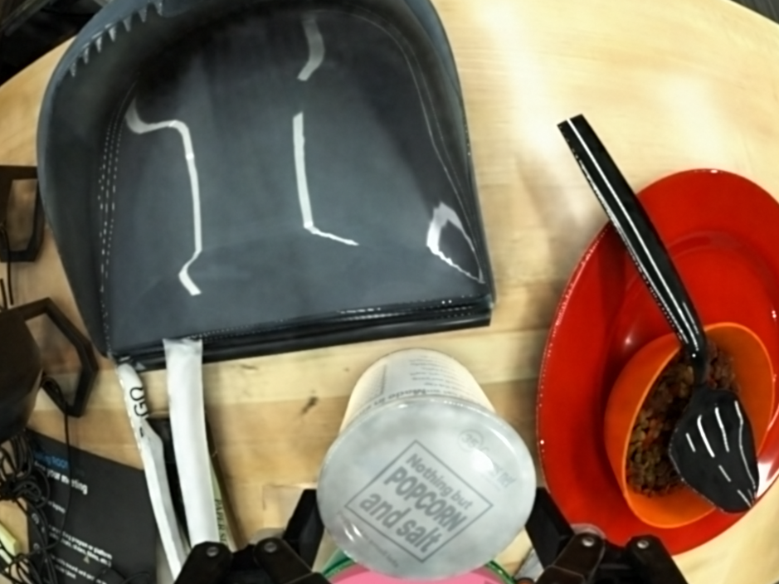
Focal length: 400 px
Question: How far forward of the tool tip is the dark gray dustpan at (x=179, y=201), along the tool axis?
A. 0.02 meters
B. 0.04 meters
C. 0.09 meters
Answer: B. 0.04 meters

Question: the black spoon at (x=717, y=425) relative to the jaws, all three axes please
A. right: 0.17 meters, then up: 0.02 meters, then forward: 0.01 meters
B. left: 0.17 meters, then up: 0.02 meters, then forward: 0.01 meters
Answer: A. right: 0.17 meters, then up: 0.02 meters, then forward: 0.01 meters

Question: Along the approach direction, how far must the gripper still advance to reach the orange bowl at (x=625, y=387), in m?
Answer: 0.02 meters

Question: Relative to my gripper, is the dark gray dustpan at (x=179, y=201) on the left or the right?
A. left
B. right
Answer: A. left

